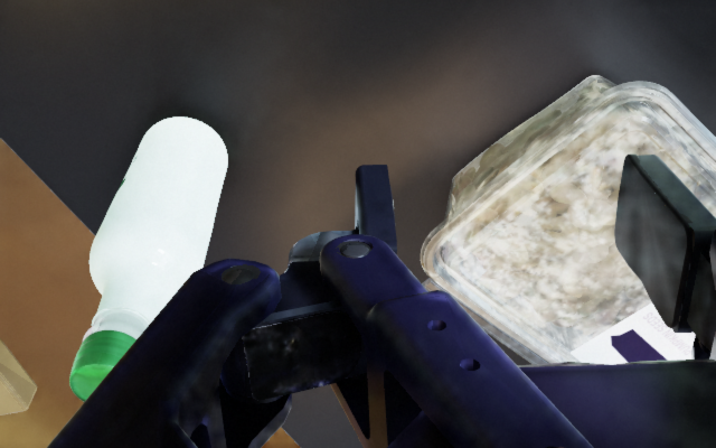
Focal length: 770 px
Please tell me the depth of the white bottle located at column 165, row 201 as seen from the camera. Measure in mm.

about 339 millimeters

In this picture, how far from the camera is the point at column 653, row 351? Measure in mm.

about 399 millimeters

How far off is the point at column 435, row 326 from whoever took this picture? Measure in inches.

about 3.9 inches

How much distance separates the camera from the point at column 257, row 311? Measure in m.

about 0.114 meters

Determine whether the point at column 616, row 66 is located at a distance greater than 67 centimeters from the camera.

no

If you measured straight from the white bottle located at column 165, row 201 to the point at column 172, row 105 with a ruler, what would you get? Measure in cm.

about 8.1 centimeters

